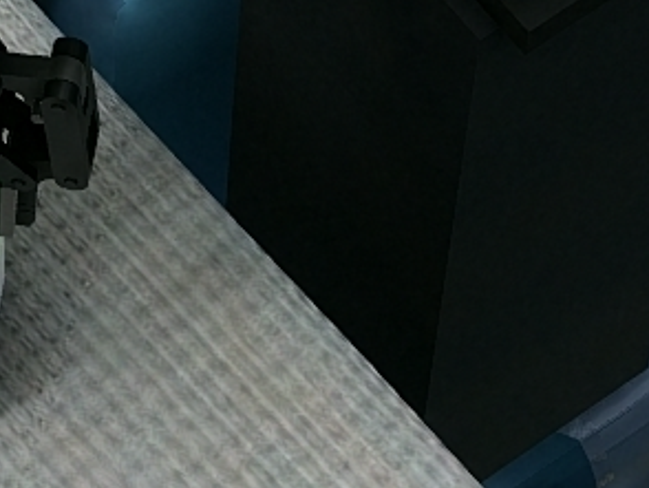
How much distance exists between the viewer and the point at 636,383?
101.05 inches

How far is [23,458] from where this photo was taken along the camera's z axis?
2036mm

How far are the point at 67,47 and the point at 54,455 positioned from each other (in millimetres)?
225

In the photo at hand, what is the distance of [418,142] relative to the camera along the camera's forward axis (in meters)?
2.242

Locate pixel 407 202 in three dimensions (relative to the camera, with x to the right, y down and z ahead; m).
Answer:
(0.034, -0.017, 2.289)

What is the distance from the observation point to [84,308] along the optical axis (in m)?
2.064

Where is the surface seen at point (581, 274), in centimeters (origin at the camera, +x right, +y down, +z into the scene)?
(11.0, 1.3, 240.6)

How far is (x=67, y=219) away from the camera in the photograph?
208.1cm

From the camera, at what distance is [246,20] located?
2.329 m

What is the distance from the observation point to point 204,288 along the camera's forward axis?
6.789 feet

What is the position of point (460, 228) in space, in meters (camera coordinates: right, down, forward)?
(0.055, -0.006, 2.269)

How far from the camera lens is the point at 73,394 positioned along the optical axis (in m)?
2.048

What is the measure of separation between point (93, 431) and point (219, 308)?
68mm

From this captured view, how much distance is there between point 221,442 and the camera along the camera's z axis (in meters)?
2.041
